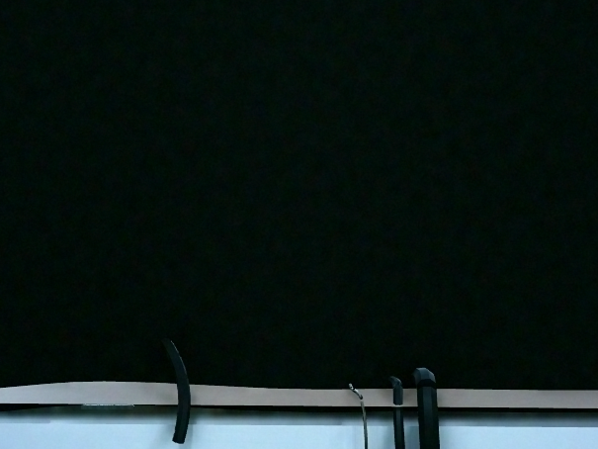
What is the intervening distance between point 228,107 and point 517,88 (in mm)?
144

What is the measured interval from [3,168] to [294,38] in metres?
0.153

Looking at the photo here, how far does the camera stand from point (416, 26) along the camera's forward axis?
2.345 feet

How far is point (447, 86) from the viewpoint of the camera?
2.370 ft

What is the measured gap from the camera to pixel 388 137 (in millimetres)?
721

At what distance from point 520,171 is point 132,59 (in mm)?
200

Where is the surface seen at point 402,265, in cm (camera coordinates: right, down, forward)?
(5.2, 2.1, 73.3)

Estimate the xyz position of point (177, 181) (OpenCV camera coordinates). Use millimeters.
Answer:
(-60, -21, 716)

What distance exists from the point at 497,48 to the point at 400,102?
55 millimetres

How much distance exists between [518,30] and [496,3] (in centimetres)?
1.7

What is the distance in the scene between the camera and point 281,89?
71.1 centimetres

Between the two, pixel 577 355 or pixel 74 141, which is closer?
pixel 74 141

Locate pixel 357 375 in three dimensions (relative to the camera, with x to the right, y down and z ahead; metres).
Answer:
(0.029, 0.076, 0.737)

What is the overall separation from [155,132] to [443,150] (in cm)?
14.3

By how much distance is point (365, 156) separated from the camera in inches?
28.34

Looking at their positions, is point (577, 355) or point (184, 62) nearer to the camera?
point (184, 62)

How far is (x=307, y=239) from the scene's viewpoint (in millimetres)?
722

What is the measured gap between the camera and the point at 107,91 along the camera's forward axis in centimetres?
70.5

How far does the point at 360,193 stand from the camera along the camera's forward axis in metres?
0.722

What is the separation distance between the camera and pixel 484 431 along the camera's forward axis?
71.7 cm
